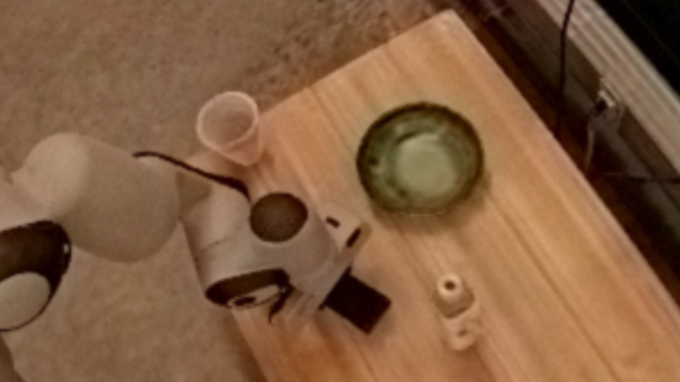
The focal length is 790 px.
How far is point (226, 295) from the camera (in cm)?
98.0
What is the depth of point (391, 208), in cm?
123.2
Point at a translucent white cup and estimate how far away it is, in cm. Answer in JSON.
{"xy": [230, 125], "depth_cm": 133.5}
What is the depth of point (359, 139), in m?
1.333
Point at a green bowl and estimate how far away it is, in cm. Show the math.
Pixel: (410, 146)
Opposite edges: (356, 159), (484, 159)
Size in pixels = 484 - 356 = 128 px
True size: about 20.6 cm
Distance from the camera = focal length * true size / size in pixels = 790 * 20.6 / 128 = 127.1 cm
